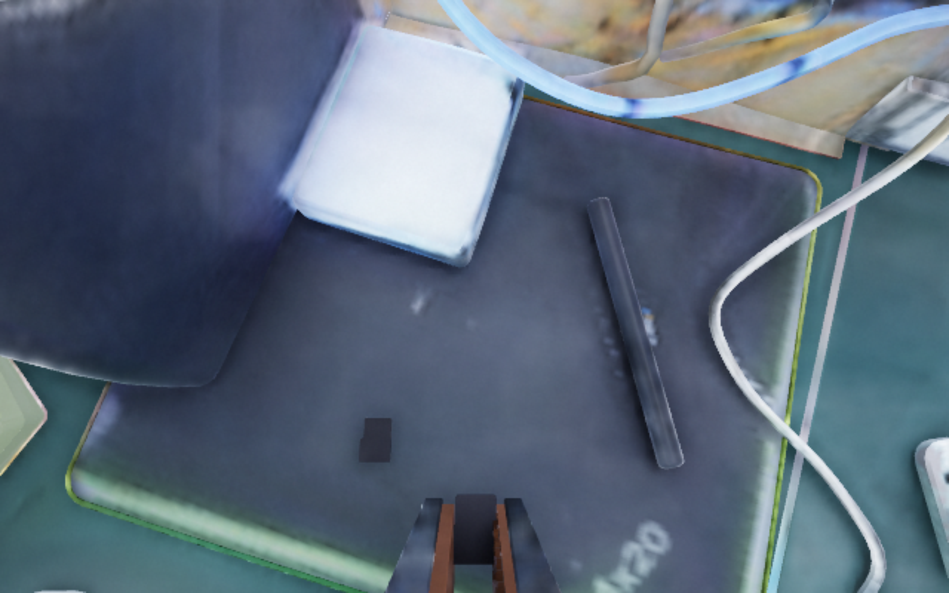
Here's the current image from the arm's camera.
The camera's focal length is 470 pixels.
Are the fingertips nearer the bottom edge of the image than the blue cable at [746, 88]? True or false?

True.

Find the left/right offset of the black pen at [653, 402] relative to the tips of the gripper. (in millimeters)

Right: 62 millimeters.

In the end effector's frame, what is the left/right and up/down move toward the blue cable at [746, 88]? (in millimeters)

Right: 76 millimeters, up: 119 millimeters.

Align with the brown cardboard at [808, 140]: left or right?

Right.

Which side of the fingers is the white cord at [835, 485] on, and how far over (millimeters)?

Right: 124 millimeters.

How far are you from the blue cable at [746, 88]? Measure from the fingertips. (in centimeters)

14.3 centimeters.

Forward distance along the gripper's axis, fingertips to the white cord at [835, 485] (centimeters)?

4.6 centimeters.

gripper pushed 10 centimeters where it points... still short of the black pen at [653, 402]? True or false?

False.

